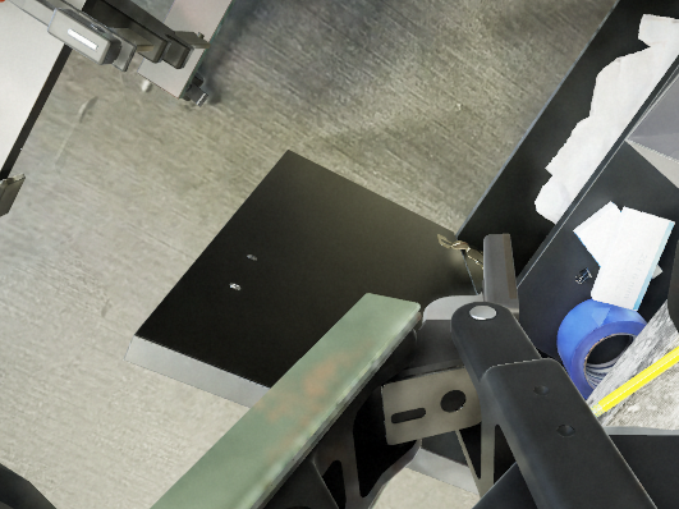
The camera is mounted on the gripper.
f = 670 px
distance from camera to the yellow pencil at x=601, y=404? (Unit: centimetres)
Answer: 38.2 centimetres
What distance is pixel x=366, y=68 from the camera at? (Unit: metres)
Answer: 1.160 metres
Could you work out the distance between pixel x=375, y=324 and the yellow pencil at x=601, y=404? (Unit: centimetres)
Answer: 32.1 centimetres
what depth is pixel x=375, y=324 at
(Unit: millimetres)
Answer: 113 millimetres
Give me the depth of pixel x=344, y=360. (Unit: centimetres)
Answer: 10.4 centimetres
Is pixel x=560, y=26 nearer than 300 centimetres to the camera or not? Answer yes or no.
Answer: yes
